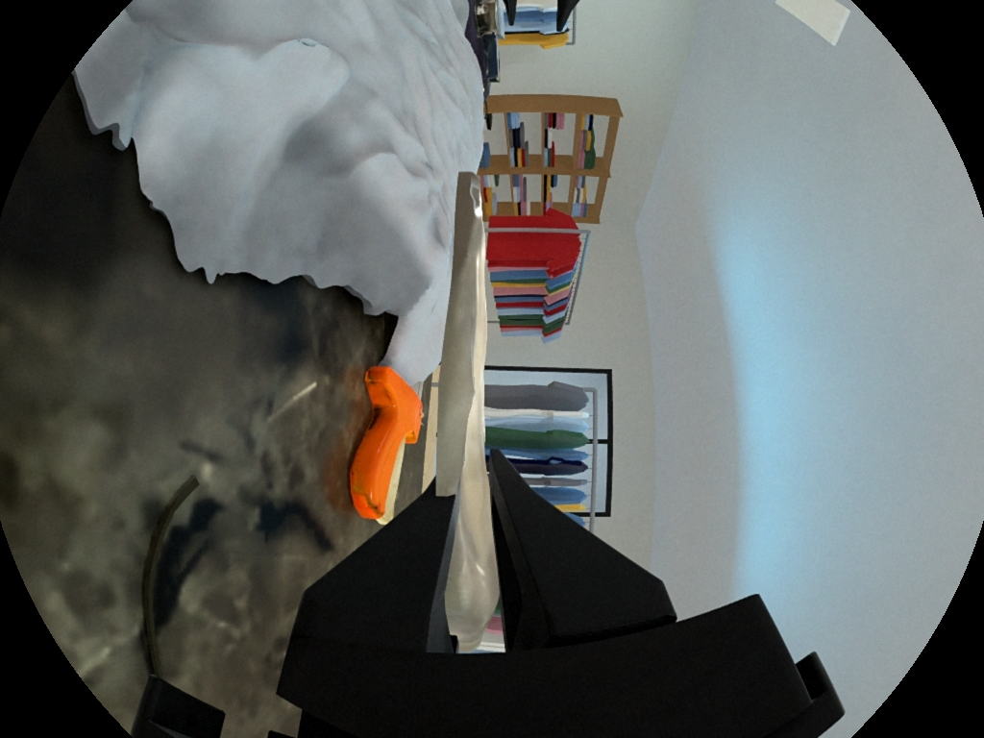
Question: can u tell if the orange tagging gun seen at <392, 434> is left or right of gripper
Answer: left

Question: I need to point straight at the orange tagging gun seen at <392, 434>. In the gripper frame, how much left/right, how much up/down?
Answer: left: 6.9 centimeters and down: 9.6 centimeters

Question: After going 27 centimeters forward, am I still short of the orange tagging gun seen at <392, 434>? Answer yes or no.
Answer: no

